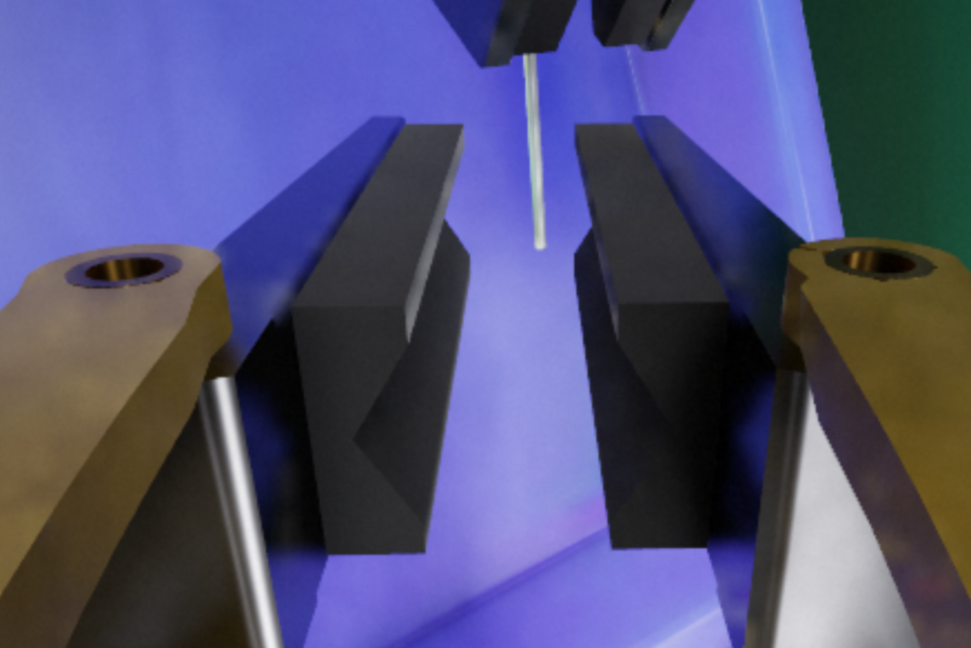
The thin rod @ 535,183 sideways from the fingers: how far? Right 2 mm.
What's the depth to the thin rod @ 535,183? 138 mm.
